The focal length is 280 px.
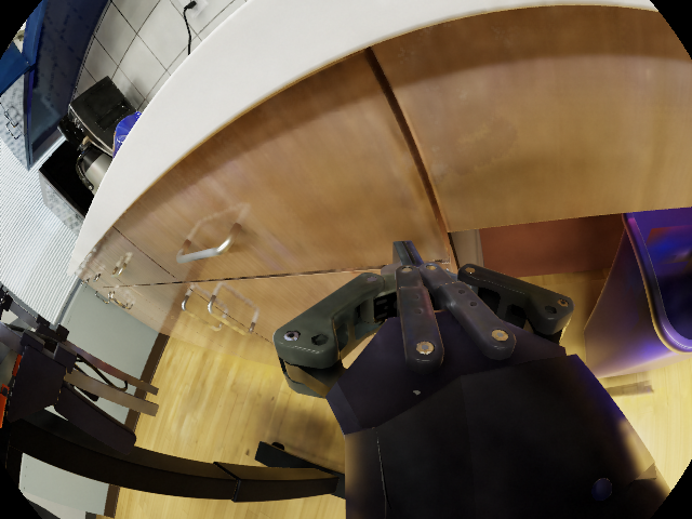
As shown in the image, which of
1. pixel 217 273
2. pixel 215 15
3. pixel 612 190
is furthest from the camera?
pixel 215 15

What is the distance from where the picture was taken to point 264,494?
0.378 m

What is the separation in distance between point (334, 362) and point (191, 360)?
1.633 m

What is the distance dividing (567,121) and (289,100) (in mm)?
142

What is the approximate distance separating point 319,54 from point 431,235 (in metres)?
0.140

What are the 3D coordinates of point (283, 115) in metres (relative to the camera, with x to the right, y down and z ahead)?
(-0.034, -0.079, 0.134)

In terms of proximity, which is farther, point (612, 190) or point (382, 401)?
point (612, 190)

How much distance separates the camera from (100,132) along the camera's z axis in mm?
560

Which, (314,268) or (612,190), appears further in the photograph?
(314,268)

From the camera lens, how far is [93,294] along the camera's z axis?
118.5cm

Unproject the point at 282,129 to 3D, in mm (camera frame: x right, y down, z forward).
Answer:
(-36, -74, 142)

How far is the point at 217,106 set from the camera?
102 millimetres

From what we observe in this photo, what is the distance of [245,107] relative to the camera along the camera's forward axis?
101 millimetres

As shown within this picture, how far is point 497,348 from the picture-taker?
0.233 feet

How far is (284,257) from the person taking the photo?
26.1cm

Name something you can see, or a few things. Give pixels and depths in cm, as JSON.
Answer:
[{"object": "wooden drawer", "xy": [111, 252], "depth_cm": 42.9}]

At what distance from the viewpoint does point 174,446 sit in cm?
100.9

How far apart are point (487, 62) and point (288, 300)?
326mm
